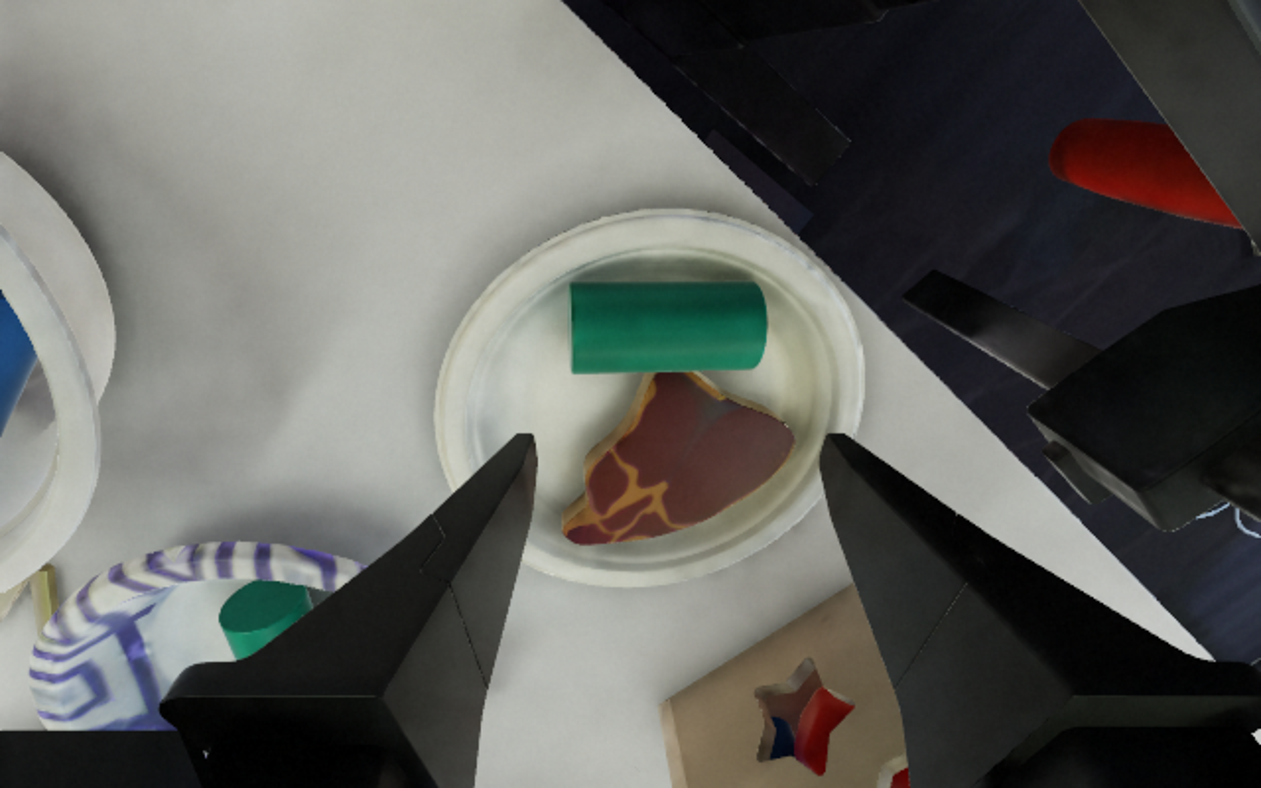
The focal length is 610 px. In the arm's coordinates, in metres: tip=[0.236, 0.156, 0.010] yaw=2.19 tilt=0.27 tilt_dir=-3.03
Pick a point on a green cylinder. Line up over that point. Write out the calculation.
Green cylinder: pixel (613, 324)
Going straight down, the gripper lands at: (646, 356)
Gap right in the image ≈ -0.010 m
Gap up in the image ≈ 0.011 m
Image right, in the arm's axes = (cos(yaw), sin(yaw)) = (cos(2.19), sin(2.19)) = (-0.580, 0.814)
Image up, in the arm's axes = (-sin(yaw), cos(yaw)) = (-0.814, -0.580)
Move = gap right × image right + gap up × image up = -0.010 × (-0.580, 0.814) + 0.011 × (-0.814, -0.580) = (-0.003, -0.015) m
New position = tip + move = (0.236, 0.156) + (-0.003, -0.015) = (0.233, 0.141) m
Length of the move = √((-0.003)² + (-0.015)²) = 0.015 m
Lined up before moving (within 0.02 m)? 0.015 < 0.02, so yes
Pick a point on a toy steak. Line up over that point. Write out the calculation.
Toy steak: pixel (706, 465)
Going straight down, the gripper lands at: (646, 356)
Gap right in the image ≈ 0.026 m
Gap up in the image ≈ -0.054 m
Image right, in the arm's axes = (cos(yaw), sin(yaw)) = (cos(2.19), sin(2.19)) = (-0.580, 0.814)
Image up, in the arm's axes = (-sin(yaw), cos(yaw)) = (-0.814, -0.580)
Move = gap right × image right + gap up × image up = 0.026 × (-0.580, 0.814) + (-0.054) × (-0.814, -0.580) = (0.029, 0.052) m
New position = tip + move = (0.236, 0.156) + (0.029, 0.052) = (0.265, 0.208) m
Length of the move = √(0.029² + 0.052²) = 0.060 m
Lined up before moving (within 0.02 m)? 0.060 ≥ 0.02, so no
